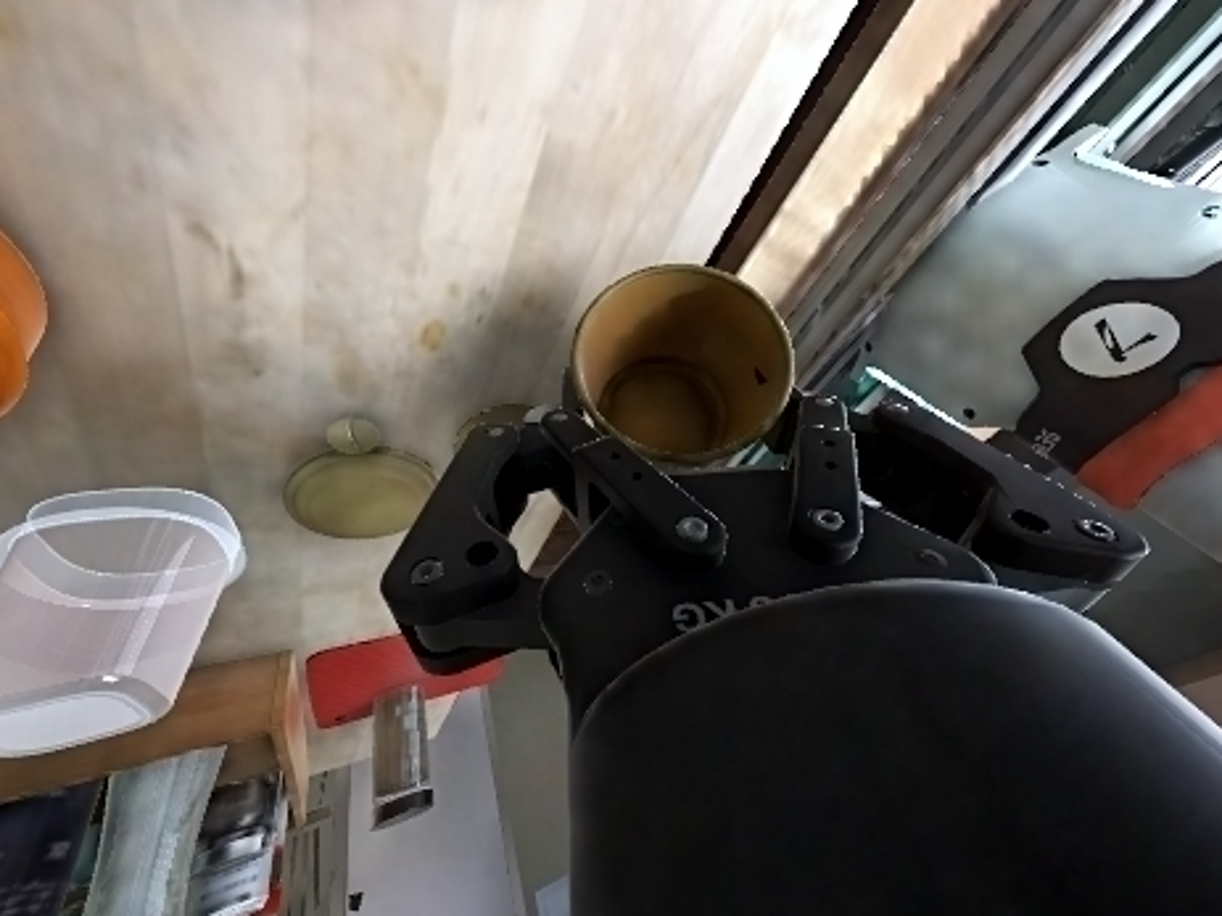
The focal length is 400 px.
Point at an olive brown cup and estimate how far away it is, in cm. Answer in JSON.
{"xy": [674, 384], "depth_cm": 18.9}
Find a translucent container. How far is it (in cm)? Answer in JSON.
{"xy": [149, 587], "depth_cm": 15.4}
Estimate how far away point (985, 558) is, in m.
0.082
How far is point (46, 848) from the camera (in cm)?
22.0
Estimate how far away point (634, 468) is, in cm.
8.9
